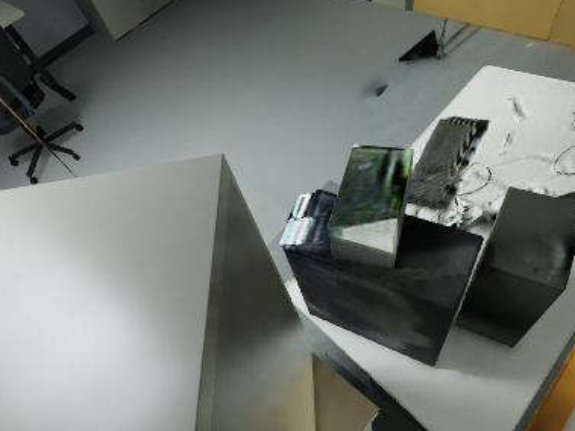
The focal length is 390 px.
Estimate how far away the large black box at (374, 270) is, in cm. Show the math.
True size ≈ 40.7 cm
Endpoints: (282, 236), (461, 302)
Size in the image = sqrt((461 - 282)^2 + (302 - 236)^2) = 191 px
Distance from the camera = focal length * true size / size in the image = 390 * 40.7 / 191 = 83.1 cm
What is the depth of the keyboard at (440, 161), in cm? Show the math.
True size ≈ 14.4 cm
Endpoints: (423, 153), (457, 170)
Size in the image = sqrt((457 - 423)^2 + (170 - 153)^2) = 38 px
Distance from the camera = focal length * true size / size in the image = 390 * 14.4 / 38 = 147.8 cm
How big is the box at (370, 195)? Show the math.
True size ≈ 24.7 cm
Endpoints: (357, 260), (381, 147)
Size in the image = sqrt((381 - 357)^2 + (260 - 147)^2) = 116 px
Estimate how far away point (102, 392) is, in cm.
33.3
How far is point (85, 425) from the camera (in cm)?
32.1
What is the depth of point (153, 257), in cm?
39.7
